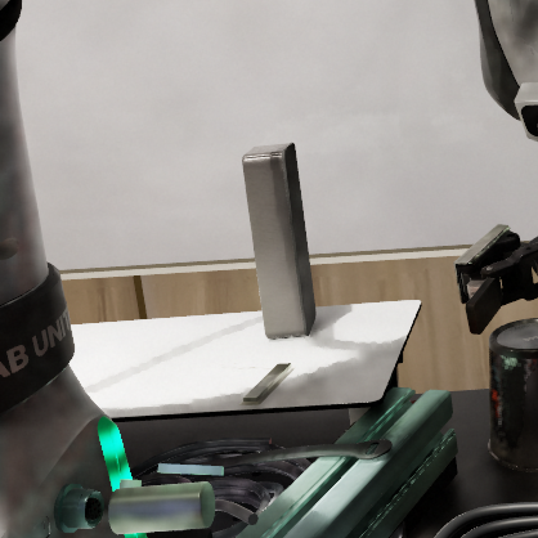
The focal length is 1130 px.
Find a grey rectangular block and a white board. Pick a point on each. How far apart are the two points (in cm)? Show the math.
Grey rectangular block: at (288, 247), depth ≈ 74.6 cm
White board: at (196, 376), depth ≈ 70.1 cm
Difference in the image plane ≈ 9.3 cm
Depth difference = 74.6 - 70.1 = 4.5 cm
Total distance = √(difference in the image plane² + depth difference²) = √(9.3² + 4.5²) = 10.3 cm
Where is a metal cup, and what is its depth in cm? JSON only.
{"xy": [529, 433], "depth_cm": 64.9}
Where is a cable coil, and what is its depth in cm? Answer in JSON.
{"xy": [491, 520], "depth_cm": 58.5}
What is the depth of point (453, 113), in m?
1.081
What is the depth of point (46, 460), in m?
0.407
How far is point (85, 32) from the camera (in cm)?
111.2
